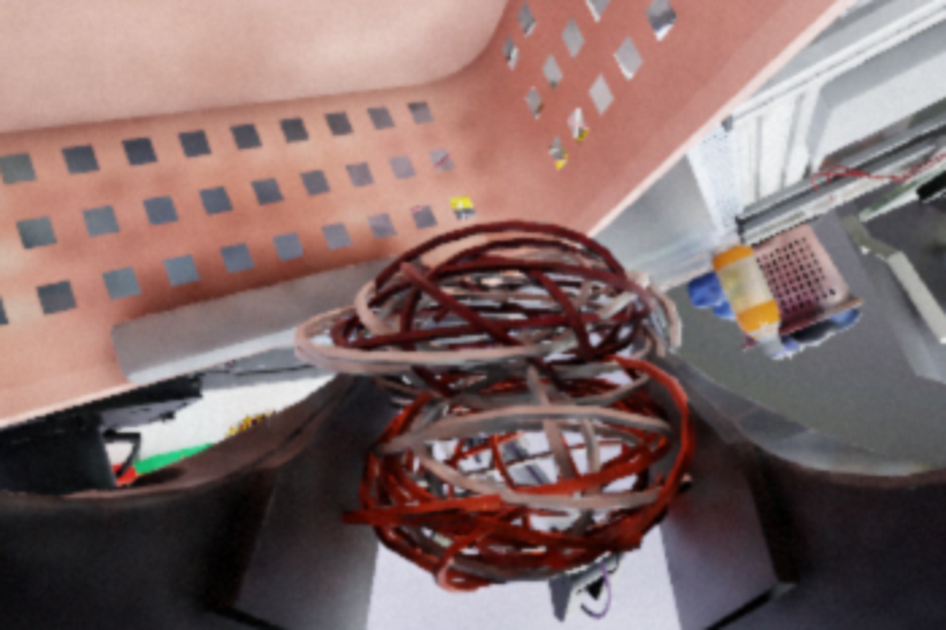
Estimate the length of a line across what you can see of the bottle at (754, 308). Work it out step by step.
Actual size ≈ 18.0 cm
Edge pixels: (728, 249), (774, 353)
Size in the image = √((774 - 728)² + (353 - 249)²) = 114 px
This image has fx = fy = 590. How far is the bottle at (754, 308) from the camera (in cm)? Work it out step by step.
Distance from the camera = focal length × actual size / size in the image = 590 × 18.0 / 114 = 93.2 cm
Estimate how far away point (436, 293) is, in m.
0.101
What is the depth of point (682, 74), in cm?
14.8
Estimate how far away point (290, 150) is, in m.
0.198
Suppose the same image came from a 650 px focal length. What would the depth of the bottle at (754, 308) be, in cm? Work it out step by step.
Distance from the camera = focal length × actual size / size in the image = 650 × 18.0 / 114 = 102.6 cm
